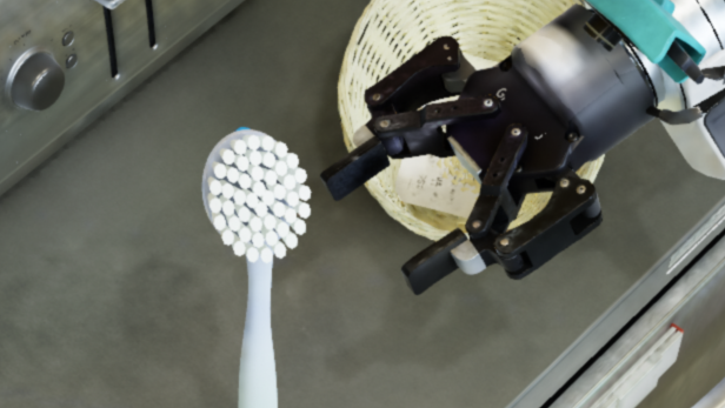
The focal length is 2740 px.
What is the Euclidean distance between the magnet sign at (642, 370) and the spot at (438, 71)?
0.9 ft
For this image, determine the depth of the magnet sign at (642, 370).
5.5 ft
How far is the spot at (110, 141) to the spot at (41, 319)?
0.5 ft
